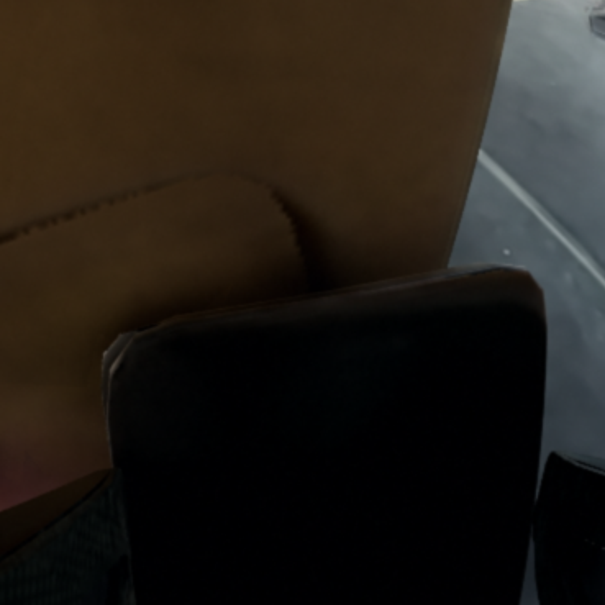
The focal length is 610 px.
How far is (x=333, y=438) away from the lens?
0.276 ft

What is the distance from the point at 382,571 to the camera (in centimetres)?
9.1

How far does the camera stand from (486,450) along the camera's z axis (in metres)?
0.09

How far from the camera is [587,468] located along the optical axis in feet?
0.23

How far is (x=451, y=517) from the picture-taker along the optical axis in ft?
0.30

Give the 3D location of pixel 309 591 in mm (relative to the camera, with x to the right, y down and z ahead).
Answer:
(2, 45, 88)

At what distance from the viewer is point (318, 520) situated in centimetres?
8.6

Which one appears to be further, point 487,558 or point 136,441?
point 487,558

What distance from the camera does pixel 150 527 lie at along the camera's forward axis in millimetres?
79

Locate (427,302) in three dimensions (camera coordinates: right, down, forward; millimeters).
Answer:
(17, 0, 85)

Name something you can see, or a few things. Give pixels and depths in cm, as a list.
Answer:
- black phone [261, 571]: 8.5 cm

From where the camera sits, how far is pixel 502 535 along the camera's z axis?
9.7 centimetres

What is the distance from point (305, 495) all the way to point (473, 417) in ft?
0.09

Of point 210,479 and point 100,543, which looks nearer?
point 100,543

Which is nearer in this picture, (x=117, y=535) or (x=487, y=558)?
(x=117, y=535)

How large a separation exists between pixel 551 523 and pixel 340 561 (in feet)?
0.10
